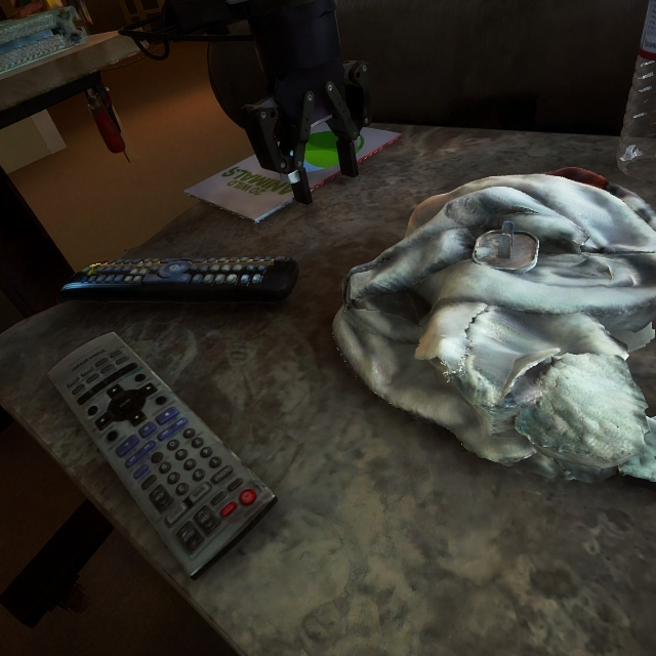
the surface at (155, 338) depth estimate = 363 millimetres.
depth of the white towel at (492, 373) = 206 millimetres.
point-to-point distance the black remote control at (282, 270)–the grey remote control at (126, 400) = 140 millimetres.
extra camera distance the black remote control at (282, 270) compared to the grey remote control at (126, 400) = 67 millimetres.
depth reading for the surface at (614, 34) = 423 millimetres.
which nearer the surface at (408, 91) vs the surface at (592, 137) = The surface at (592, 137).
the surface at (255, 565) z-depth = 217 millimetres.
